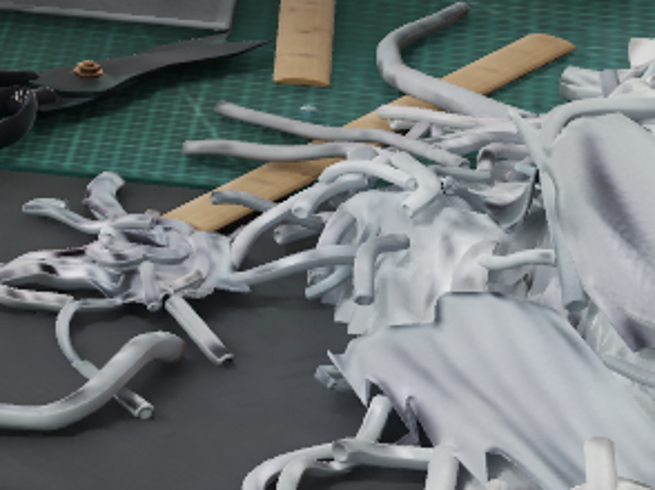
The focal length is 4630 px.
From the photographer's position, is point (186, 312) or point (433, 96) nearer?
point (186, 312)

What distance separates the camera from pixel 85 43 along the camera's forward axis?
2205 mm

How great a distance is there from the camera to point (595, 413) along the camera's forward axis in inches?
69.84

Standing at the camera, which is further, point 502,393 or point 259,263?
point 259,263

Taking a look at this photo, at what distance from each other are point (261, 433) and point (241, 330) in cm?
10.2

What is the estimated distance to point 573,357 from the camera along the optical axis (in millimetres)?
1799

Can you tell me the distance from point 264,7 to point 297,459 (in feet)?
1.83

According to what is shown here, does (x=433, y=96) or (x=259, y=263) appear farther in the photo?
(x=433, y=96)

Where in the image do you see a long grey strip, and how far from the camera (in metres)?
(288, 123), 2.102 metres

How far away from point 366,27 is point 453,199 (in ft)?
1.00

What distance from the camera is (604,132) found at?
6.123 ft

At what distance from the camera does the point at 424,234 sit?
1924 mm

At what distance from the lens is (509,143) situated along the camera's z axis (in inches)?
81.75

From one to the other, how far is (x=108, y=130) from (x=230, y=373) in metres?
0.27

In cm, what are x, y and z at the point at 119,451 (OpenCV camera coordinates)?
(-8.0, 7.9, 177.8)

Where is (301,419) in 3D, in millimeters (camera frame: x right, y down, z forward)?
(-10, 69, 1820)

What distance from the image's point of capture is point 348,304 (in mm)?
1917

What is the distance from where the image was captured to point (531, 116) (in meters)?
2.12

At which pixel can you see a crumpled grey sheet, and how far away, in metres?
(486, 390), 1.789 metres
